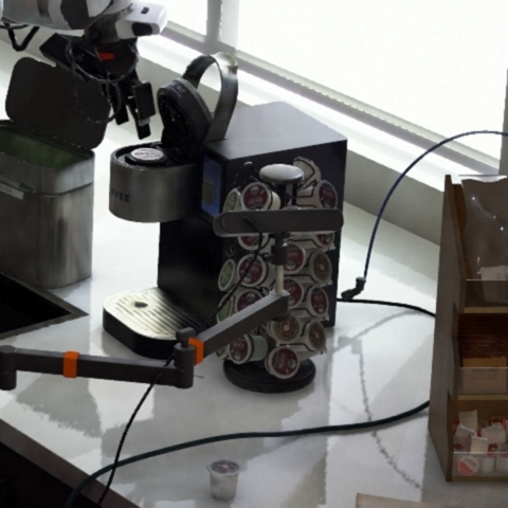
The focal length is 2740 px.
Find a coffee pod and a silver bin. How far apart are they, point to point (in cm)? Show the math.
Coffee pod: at (289, 359), depth ≈ 419.5 cm
Silver bin: at (28, 177), depth ≈ 451.2 cm
Gap across the image ≈ 50.6 cm
Depth gap = 451.2 - 419.5 = 31.7 cm
Total distance = √(gap across the image² + depth gap²) = √(50.6² + 31.7²) = 59.7 cm
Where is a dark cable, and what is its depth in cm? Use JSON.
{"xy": [413, 411], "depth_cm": 416.7}
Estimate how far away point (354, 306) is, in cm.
454.8
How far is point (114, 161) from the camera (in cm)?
430.5
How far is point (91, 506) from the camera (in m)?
3.982
